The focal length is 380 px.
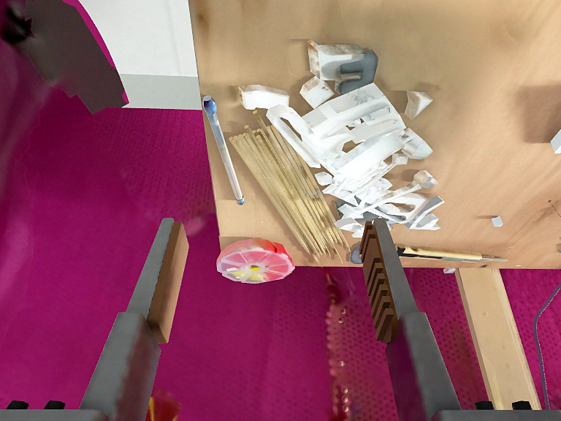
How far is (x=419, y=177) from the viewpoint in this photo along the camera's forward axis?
15.49 inches

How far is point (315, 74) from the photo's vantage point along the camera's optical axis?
0.291 meters

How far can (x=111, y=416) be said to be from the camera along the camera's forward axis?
84 millimetres

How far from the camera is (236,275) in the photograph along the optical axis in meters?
0.541

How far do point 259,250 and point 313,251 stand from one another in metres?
0.082

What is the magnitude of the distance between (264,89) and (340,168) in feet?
0.336

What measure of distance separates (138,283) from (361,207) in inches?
12.52

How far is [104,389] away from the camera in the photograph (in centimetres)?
8.7

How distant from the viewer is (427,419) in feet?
0.275

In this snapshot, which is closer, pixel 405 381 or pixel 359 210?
pixel 405 381

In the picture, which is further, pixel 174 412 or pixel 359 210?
pixel 174 412

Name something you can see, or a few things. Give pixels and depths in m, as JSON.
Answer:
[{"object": "white foam offcut", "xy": [298, 125], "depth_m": 0.313}, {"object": "round pink compartment box", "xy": [270, 262], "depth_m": 0.510}, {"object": "wooden skewer", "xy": [271, 196], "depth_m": 0.414}]

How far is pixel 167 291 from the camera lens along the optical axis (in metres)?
0.115

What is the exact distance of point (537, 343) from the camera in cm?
56.4

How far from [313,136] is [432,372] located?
0.250m

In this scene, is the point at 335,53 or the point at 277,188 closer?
the point at 335,53

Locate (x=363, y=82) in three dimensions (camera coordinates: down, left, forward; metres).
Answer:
(-0.102, -0.066, 0.301)

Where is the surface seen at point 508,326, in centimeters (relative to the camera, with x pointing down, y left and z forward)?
(16.6, -32.7, 54.1)
